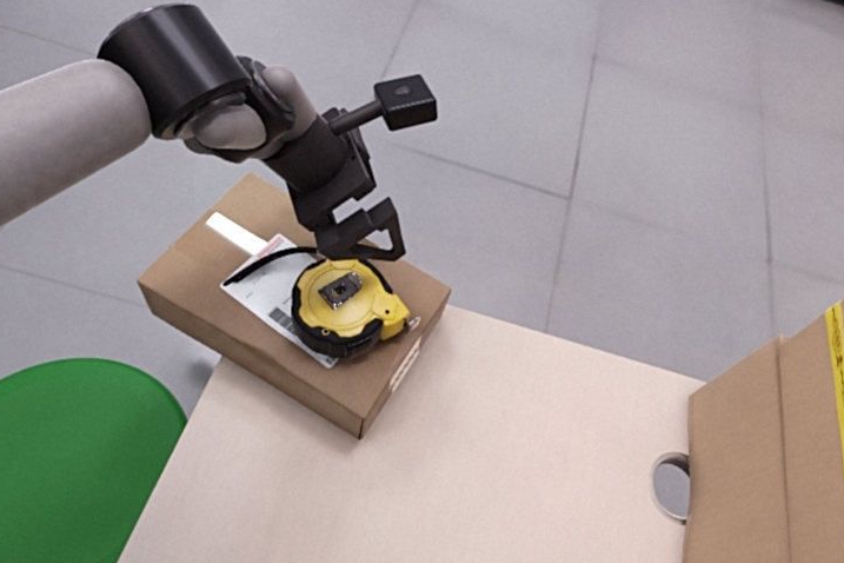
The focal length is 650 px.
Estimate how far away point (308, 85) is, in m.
1.79
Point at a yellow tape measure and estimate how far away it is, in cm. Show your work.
Position in the image: (341, 310)
Edges: (305, 345), (383, 277)
Size in the image = sqrt((383 - 305)**2 + (345 - 277)**2) = 103 px
Actual size ~ 8.9 cm
Depth = focal length * actual size / size in the image = 650 * 8.9 / 103 = 56.2 cm
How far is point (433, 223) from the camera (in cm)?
164.3
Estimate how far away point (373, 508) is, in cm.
59.1
